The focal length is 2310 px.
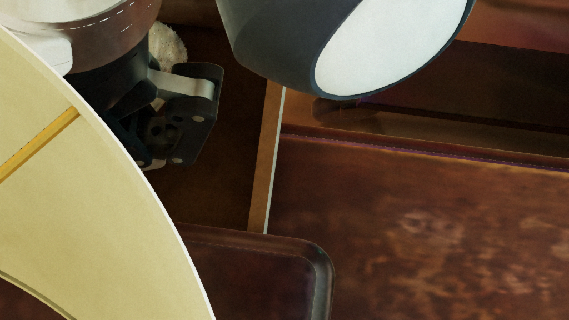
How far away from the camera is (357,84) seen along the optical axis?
2.818 ft

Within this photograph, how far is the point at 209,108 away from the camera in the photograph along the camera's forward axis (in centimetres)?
103.8

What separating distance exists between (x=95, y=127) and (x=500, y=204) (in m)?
0.73

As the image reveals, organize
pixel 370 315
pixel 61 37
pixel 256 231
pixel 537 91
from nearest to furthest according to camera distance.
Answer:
1. pixel 61 37
2. pixel 256 231
3. pixel 370 315
4. pixel 537 91

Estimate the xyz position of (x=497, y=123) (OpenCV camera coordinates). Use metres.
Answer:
(0.183, -0.031, 1.991)

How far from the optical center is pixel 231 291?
3.545 ft

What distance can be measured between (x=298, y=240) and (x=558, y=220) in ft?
0.60

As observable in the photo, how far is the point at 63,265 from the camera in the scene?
69.6cm

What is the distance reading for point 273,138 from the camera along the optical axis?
1.14 metres

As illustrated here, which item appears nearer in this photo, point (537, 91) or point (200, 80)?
point (200, 80)

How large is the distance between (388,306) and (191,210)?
4.48 inches

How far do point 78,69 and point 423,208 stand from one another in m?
0.32

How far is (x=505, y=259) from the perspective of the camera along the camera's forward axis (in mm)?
1211

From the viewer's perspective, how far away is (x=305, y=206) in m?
1.22

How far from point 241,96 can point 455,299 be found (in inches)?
6.06

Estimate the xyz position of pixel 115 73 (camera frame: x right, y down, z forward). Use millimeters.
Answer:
(-72, -37, 987)

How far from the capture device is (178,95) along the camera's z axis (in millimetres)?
1042

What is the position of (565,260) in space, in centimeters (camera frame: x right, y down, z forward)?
(14.7, 5.2, 121.1)

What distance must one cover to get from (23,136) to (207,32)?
2.110 ft

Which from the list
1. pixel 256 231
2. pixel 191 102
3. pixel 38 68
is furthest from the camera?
pixel 256 231

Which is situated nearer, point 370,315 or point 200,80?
point 200,80

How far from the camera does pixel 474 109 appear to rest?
78.12 inches
